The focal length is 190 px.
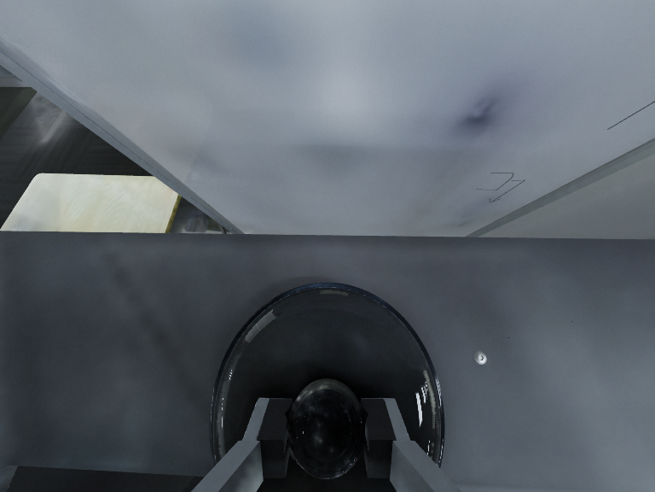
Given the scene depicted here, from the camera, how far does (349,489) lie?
0.261ft

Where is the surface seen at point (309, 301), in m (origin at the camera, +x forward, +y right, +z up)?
(0.108, -0.010, -0.031)

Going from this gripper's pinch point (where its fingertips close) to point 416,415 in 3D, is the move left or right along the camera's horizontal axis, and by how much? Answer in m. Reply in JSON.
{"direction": "right", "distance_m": 0.042}

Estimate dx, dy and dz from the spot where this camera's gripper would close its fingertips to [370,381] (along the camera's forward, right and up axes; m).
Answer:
(0.005, 0.021, 0.008)

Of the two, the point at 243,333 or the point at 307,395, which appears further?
the point at 243,333

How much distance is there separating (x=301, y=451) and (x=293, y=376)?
0.026 m

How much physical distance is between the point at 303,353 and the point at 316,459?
0.037 m

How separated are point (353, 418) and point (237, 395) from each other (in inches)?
2.19

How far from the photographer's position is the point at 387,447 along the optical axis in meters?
0.067

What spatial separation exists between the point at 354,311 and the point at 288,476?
0.240 ft

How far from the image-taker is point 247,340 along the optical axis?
101mm

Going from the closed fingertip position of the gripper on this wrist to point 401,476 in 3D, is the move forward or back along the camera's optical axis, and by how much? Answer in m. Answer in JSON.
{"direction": "back", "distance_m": 0.023}

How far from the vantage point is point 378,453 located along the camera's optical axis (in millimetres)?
68

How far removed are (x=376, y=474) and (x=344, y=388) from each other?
2.8 cm

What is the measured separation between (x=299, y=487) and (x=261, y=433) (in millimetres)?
37

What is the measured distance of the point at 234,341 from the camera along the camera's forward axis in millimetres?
109

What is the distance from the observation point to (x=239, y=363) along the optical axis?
9.7 cm

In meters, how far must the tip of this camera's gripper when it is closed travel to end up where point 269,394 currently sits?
0.027

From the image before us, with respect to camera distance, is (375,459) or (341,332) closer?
(375,459)

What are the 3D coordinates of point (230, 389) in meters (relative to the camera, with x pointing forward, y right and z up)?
(0.093, -0.047, -0.070)

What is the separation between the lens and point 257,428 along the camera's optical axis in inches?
2.76

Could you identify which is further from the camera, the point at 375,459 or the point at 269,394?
the point at 269,394

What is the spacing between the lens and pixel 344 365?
0.094 metres

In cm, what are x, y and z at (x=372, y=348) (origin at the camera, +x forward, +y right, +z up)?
(9.7, 2.3, -5.2)

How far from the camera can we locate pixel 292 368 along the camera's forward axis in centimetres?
9.4
